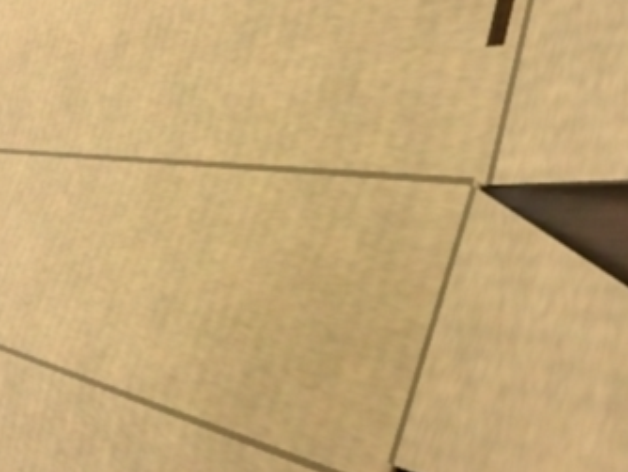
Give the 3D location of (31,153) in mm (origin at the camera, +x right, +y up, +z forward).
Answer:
(-103, 30, 288)

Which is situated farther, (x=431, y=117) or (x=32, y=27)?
(x=32, y=27)

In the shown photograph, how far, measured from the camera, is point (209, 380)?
197mm

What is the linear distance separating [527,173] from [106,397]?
0.421ft

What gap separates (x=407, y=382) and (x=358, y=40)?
90 mm

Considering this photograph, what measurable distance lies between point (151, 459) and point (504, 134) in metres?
0.12

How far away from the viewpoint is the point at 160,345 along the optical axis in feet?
0.70

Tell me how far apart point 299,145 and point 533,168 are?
0.219 feet

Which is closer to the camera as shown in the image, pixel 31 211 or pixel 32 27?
pixel 31 211

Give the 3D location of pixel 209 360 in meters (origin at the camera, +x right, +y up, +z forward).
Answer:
(-0.027, -0.032, 0.200)

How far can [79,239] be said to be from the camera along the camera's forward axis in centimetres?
25.1

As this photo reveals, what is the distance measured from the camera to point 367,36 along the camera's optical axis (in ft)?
0.67

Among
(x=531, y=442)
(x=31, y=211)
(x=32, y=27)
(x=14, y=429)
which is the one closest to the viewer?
(x=531, y=442)

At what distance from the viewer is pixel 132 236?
23.7 cm

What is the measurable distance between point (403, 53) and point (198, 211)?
0.07m

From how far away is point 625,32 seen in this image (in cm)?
15.5

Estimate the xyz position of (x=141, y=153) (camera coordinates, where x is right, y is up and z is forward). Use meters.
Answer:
(-0.054, 0.026, 0.249)

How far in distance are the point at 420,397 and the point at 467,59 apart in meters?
0.08

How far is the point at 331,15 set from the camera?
21.4cm

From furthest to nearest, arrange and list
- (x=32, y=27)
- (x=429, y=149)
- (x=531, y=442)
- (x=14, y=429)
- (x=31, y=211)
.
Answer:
(x=32, y=27)
(x=31, y=211)
(x=14, y=429)
(x=429, y=149)
(x=531, y=442)

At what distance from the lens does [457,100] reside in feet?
0.60

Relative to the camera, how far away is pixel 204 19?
24.6 cm

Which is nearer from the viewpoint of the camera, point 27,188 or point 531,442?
point 531,442
